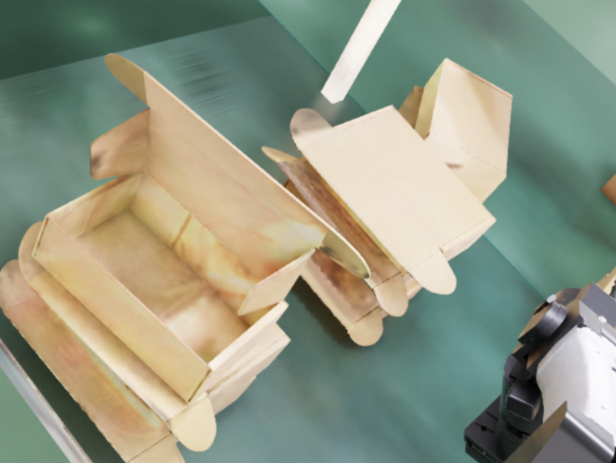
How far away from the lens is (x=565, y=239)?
1268mm

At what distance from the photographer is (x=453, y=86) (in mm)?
1077

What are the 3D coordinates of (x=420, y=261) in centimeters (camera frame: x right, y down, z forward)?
(11.8, 3.2, 83.6)

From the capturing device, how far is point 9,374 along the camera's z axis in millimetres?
789

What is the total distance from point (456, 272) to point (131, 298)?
57.8 cm

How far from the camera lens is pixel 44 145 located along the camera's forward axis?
948 mm

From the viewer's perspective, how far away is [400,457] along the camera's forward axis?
88.4cm

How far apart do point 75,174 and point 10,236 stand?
120mm

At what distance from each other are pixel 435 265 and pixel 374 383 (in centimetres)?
17.5

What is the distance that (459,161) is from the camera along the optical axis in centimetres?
99.8

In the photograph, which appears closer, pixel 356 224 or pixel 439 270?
pixel 439 270

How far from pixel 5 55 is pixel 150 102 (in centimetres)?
47.4

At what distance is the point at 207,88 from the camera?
1134 millimetres

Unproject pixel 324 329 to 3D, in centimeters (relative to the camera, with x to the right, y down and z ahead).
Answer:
(1.9, 11.5, 95.2)

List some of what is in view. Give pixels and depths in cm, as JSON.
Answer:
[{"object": "open box", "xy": [187, 225], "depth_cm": 74.1}, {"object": "untucked box", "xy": [423, 199], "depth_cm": 89.4}]

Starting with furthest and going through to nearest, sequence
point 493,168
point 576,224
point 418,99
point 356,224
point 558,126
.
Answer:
point 558,126 > point 576,224 > point 418,99 > point 493,168 > point 356,224

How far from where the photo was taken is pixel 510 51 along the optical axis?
1585 millimetres

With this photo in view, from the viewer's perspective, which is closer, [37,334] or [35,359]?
[37,334]
